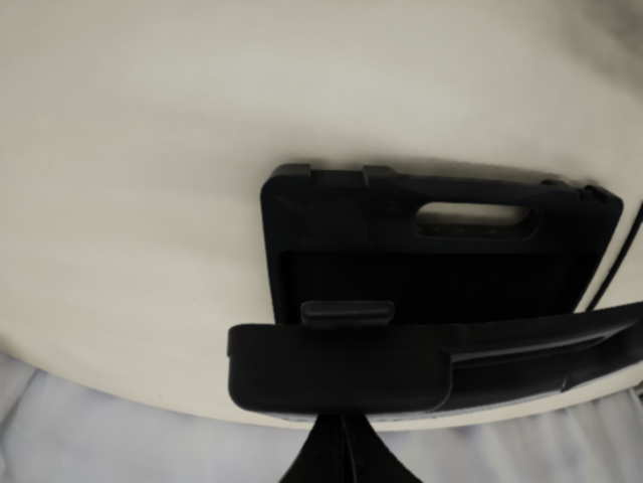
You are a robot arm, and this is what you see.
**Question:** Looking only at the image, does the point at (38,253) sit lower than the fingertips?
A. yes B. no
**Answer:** B.

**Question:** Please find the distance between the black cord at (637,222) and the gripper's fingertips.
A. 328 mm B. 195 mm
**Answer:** A.

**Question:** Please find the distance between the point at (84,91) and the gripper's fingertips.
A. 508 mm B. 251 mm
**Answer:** B.

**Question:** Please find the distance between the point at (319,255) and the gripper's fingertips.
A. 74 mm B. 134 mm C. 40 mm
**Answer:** B.

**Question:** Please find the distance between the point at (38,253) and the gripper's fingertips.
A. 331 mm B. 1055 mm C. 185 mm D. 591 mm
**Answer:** A.

